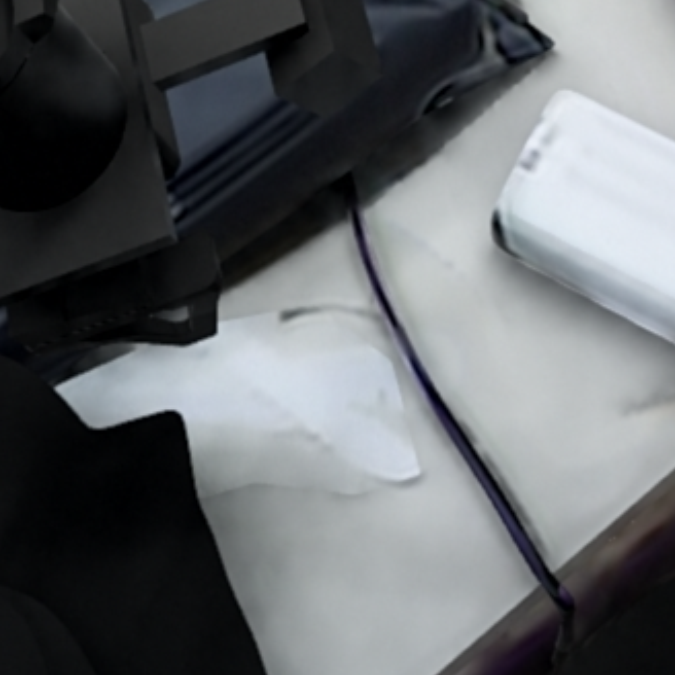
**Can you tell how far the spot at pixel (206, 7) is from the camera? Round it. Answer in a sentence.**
The range from the camera to the spot at pixel (206, 7) is 0.44 m.

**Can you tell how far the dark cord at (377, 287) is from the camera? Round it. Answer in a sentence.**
The range from the camera to the dark cord at (377, 287) is 0.60 m.

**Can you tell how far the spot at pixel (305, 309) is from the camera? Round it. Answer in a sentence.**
The range from the camera to the spot at pixel (305, 309) is 0.60 m.

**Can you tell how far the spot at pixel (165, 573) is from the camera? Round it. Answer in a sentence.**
The range from the camera to the spot at pixel (165, 573) is 0.51 m.

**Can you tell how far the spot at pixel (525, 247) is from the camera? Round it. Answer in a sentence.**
The range from the camera to the spot at pixel (525, 247) is 0.59 m.

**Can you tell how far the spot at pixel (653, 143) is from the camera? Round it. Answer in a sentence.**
The range from the camera to the spot at pixel (653, 143) is 0.59 m.

